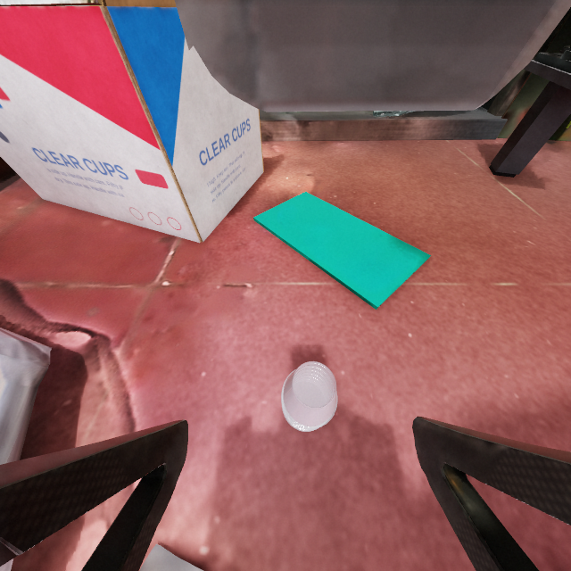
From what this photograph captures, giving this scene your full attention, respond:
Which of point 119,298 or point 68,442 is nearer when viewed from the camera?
point 68,442

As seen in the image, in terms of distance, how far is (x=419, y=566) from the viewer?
133 mm

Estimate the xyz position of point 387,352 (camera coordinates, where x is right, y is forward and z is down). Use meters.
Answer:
(0.105, 0.217, 0.069)

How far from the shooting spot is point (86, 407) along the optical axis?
188 millimetres

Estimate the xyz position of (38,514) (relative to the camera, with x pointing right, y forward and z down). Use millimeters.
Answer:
(-38, 32, 35)

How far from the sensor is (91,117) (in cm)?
21.9

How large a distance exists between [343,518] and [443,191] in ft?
1.68

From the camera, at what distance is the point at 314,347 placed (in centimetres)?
22.1

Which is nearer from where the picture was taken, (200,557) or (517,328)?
(200,557)

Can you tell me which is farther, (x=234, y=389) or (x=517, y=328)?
(x=517, y=328)

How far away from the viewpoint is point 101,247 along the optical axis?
317mm

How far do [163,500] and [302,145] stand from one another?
2.161 feet

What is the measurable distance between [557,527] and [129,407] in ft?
1.09

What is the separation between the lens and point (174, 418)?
0.18 m

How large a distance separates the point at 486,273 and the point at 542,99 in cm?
36.7

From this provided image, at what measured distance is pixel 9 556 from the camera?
3.0cm

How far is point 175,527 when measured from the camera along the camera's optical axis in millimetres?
144
